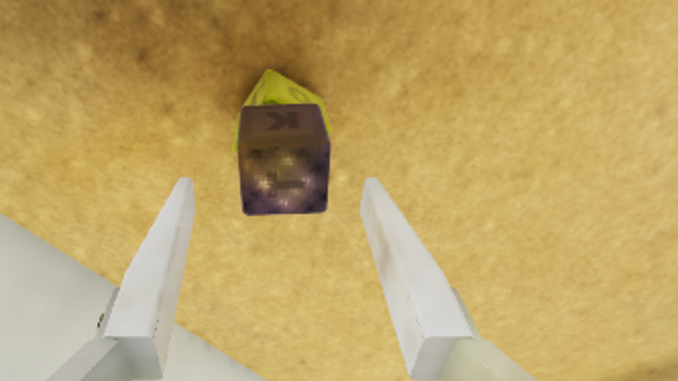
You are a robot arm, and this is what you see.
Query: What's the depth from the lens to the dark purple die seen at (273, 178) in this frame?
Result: 15.7 centimeters.
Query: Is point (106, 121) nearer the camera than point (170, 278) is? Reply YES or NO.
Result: NO.
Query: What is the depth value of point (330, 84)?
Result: 21.6 centimeters.
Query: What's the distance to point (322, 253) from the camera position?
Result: 29.6 centimeters.
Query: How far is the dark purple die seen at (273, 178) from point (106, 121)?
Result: 11.8 centimeters.
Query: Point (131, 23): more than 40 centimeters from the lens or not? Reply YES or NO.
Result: NO.
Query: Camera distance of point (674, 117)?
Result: 27.2 centimeters.
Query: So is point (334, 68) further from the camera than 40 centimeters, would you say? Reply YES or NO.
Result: NO.
